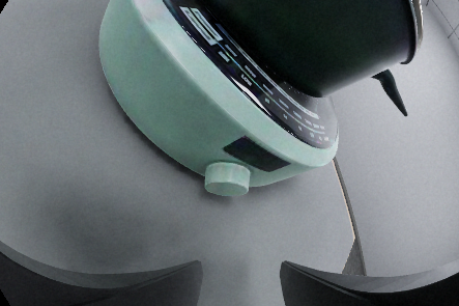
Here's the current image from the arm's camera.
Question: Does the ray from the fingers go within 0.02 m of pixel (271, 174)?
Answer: No.

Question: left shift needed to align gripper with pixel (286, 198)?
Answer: No.

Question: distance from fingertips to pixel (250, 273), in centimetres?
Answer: 6.1 cm.

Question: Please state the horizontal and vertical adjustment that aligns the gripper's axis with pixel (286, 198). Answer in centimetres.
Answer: Right by 4.8 cm / down by 2.7 cm.

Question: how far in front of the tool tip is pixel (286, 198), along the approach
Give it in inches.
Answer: 4.5 in.

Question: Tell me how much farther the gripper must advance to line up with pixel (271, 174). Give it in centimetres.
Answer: 4.6 cm.

